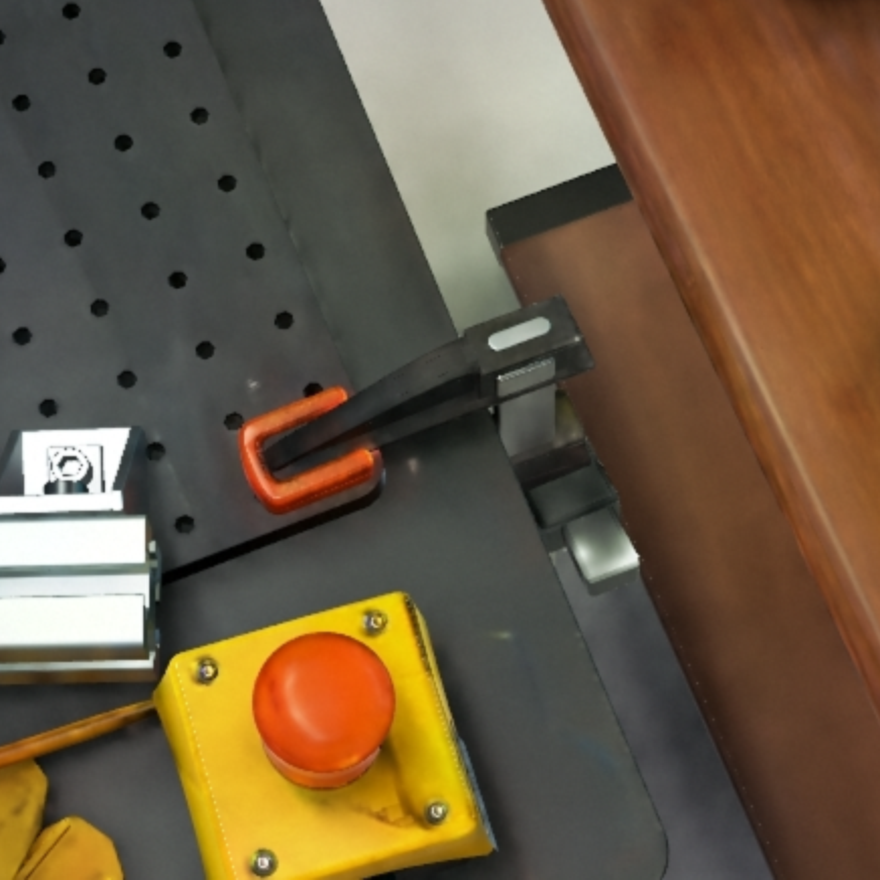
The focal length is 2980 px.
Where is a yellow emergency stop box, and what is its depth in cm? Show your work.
Position in the image: (332, 784)
Edges: (185, 799), (452, 720)
Apparent size = √((452 − 185)² + (799 − 720)²) = 278 px
Actual size ≈ 7.7 cm
Distance = focal length × actual size / apparent size = 2980 × 7.7 / 278 = 82.5 cm
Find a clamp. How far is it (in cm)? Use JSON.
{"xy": [509, 370], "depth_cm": 87.8}
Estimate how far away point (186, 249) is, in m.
0.92
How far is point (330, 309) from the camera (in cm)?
92.6
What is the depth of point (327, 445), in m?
0.89
